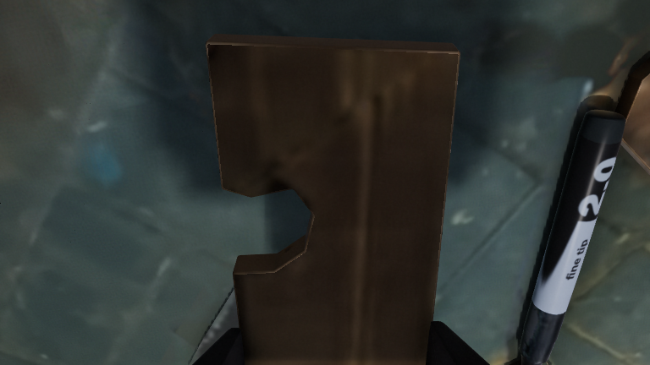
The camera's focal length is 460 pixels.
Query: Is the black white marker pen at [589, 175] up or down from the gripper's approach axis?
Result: Up.
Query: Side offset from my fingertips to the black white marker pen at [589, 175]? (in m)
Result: Right by 0.081 m.
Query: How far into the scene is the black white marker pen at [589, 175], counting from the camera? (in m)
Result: 0.146 m.
